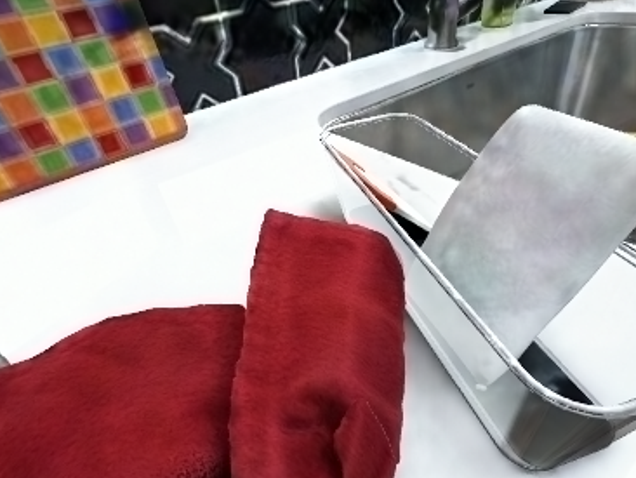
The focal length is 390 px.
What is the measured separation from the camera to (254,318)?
149 mm

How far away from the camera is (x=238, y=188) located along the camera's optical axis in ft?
1.153

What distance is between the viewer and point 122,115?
0.426 metres

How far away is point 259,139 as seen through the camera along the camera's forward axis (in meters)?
0.439

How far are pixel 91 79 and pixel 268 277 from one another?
369mm

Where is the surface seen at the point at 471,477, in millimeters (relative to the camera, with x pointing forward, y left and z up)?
(145, -58, -91)

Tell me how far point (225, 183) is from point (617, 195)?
0.300 m

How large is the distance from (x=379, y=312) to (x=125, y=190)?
0.308 meters

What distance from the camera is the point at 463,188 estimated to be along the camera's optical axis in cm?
18.3

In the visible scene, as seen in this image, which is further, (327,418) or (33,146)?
(33,146)

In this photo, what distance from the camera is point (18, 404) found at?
0.509 feet

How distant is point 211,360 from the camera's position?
0.537ft

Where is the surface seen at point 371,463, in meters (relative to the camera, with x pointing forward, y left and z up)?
(0.118, -0.016, -0.070)

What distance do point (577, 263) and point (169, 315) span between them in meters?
0.185

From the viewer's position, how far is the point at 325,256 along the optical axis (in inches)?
6.82

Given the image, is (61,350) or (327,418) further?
(61,350)

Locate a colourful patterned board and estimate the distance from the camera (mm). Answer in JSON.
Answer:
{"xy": [46, 65], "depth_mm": 382}

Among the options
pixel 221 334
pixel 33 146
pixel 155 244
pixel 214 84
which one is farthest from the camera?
pixel 214 84

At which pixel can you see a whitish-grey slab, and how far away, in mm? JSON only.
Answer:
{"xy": [588, 183], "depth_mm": 137}
